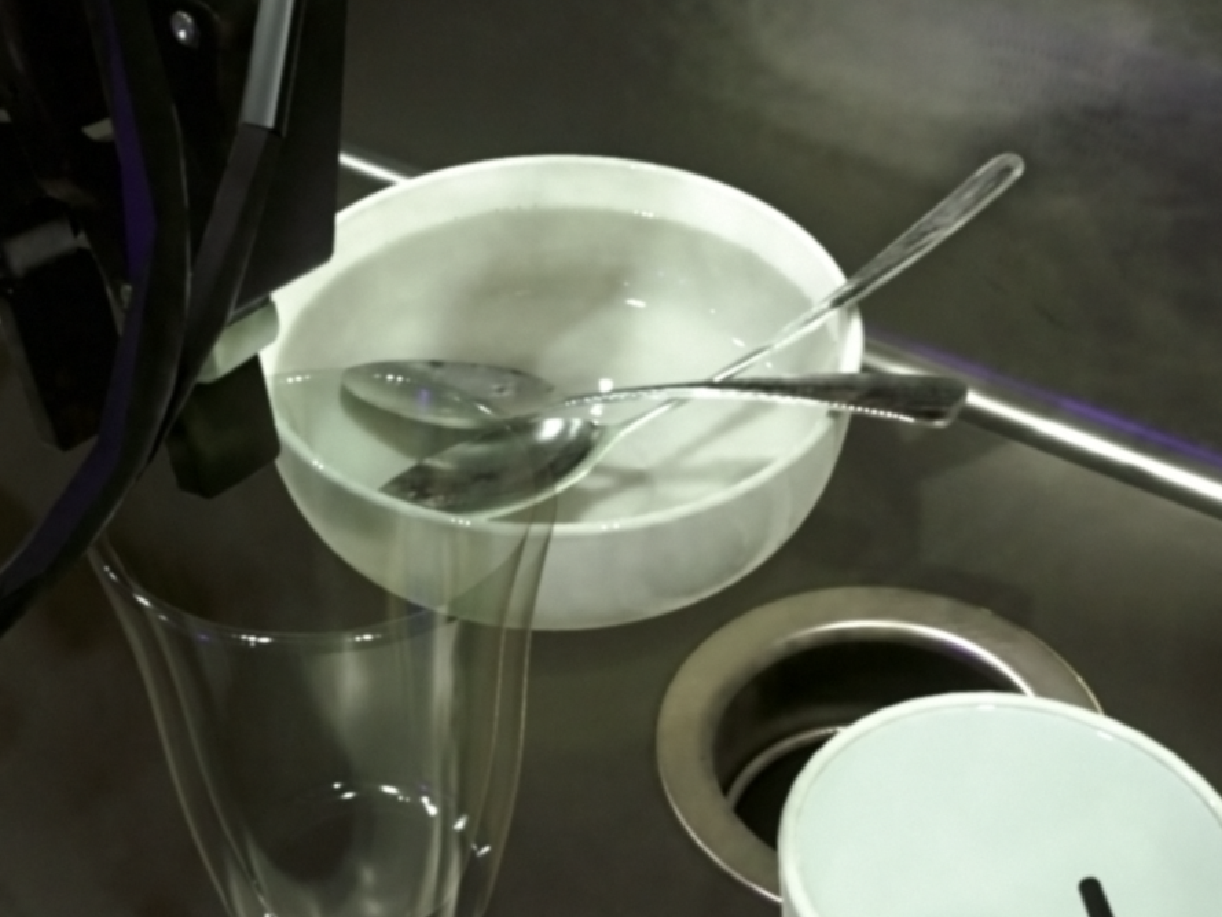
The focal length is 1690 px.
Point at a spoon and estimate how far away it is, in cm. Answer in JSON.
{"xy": [931, 402], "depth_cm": 40.7}
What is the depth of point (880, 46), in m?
0.479
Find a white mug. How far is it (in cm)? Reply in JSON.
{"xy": [975, 835], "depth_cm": 32.2}
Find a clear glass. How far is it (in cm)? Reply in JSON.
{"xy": [297, 653], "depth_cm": 29.0}
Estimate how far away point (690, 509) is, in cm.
39.7
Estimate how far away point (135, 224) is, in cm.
16.7
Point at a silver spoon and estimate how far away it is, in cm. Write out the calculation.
Location: (961, 204)
Edge pixels: (740, 373), (1021, 158)
Span in pixels = sqrt((1021 - 740)**2 + (373 - 158)**2) = 354 px
True span ~ 9.3 cm
Distance from the camera = focal length * true span / span in pixels = 1690 * 9.3 / 354 = 44.4 cm
